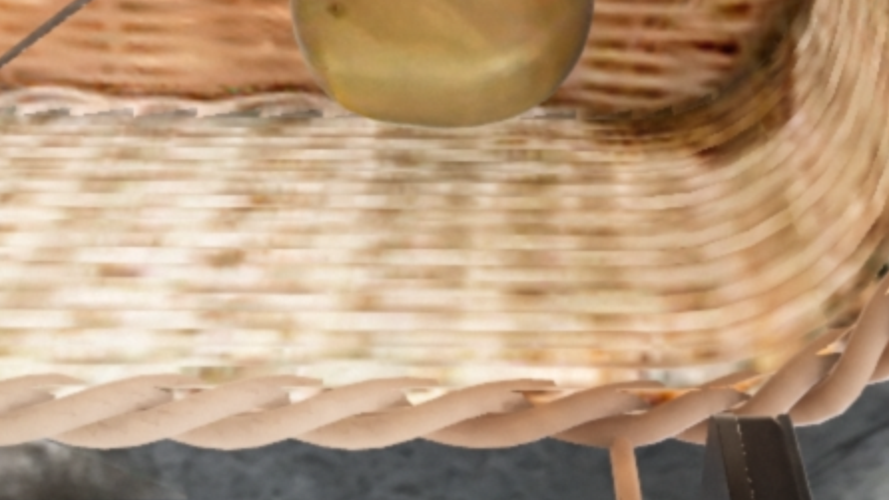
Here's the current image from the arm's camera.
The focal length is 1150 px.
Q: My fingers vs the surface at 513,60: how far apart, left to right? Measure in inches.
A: right: 0.7
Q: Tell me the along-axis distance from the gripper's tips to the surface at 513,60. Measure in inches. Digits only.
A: 5.0
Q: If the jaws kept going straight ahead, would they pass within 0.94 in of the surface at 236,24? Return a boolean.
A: False
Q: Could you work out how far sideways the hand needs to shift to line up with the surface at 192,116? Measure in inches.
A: left: 2.4
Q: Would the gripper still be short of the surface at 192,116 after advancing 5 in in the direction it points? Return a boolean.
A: True
